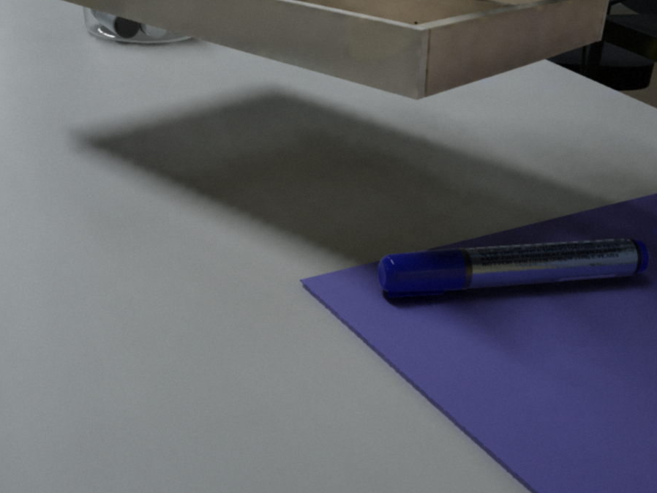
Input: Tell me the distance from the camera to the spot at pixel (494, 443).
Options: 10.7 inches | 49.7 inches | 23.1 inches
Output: 10.7 inches
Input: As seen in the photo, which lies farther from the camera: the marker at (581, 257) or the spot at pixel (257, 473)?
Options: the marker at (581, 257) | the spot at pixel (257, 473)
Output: the marker at (581, 257)
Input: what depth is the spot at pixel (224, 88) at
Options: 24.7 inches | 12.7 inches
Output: 24.7 inches
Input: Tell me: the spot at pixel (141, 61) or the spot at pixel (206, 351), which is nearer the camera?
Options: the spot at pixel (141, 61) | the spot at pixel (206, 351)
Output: the spot at pixel (206, 351)
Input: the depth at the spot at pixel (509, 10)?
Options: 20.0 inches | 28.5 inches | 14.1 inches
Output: 14.1 inches
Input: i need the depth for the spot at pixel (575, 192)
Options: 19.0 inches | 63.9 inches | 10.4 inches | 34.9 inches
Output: 19.0 inches
